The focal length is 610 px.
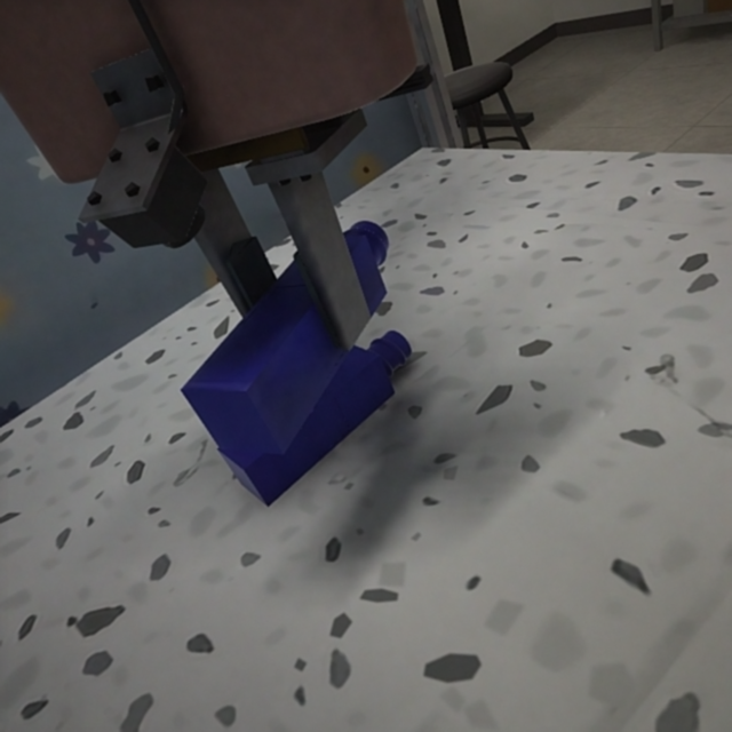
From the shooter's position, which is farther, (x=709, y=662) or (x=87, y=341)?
(x=87, y=341)

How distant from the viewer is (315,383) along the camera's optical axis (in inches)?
8.98

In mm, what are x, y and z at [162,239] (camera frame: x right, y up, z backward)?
(-60, 37, -178)

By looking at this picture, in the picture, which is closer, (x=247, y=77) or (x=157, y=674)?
(x=247, y=77)

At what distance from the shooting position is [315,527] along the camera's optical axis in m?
0.303

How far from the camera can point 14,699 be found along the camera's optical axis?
283mm

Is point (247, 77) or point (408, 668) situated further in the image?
point (408, 668)

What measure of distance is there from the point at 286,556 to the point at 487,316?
0.198 m

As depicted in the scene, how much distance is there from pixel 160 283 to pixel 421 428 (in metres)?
0.377

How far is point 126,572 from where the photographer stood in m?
0.324

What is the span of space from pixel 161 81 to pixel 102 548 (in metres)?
0.269

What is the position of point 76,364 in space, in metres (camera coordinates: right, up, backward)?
(-0.275, 0.002, -0.577)

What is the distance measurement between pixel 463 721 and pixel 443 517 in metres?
0.088

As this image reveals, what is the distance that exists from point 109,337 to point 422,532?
42.7cm

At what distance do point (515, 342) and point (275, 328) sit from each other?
0.617 feet

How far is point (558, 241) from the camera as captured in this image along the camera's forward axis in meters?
0.438

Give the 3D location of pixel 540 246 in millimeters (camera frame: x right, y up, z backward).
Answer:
(126, 87, -441)

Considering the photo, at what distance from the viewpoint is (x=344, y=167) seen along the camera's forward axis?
0.697 metres

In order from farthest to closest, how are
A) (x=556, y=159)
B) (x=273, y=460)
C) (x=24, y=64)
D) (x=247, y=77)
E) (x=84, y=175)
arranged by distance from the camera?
1. (x=556, y=159)
2. (x=273, y=460)
3. (x=84, y=175)
4. (x=24, y=64)
5. (x=247, y=77)

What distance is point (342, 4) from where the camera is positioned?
148mm

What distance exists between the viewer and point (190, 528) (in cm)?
33.3

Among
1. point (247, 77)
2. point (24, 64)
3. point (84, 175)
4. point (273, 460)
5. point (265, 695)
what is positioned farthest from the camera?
point (273, 460)

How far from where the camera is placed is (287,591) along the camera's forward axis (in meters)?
0.279
